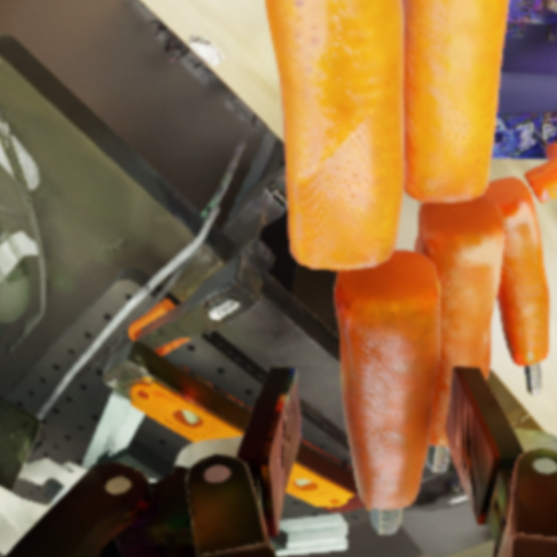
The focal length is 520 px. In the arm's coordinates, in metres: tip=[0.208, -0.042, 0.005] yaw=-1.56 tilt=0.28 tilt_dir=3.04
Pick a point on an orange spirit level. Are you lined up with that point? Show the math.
Orange spirit level: at (161, 383)
Where the gripper would land: (371, 331)
Gap right in the image ~ -0.117 m
Gap up in the image ~ -0.117 m
Image right, in the arm's axes = (cos(yaw), sin(yaw)) = (cos(-1.56), sin(-1.56)) = (0.011, -1.000)
Image up, in the arm's axes = (-sin(yaw), cos(yaw)) = (1.000, 0.011)
Move = gap right * image right + gap up * image up = -0.117 * (0.011, -1.000) + (-0.117) * (1.000, 0.011) = (-0.118, 0.116) m
Goal = tip + move = (0.208, -0.042) + (-0.118, 0.116) = (0.090, 0.074) m
Length of the move = sqrt((-0.118)**2 + 0.116**2) = 0.165 m
Lined up (within 0.02 m)? 0.165 >= 0.02, so no
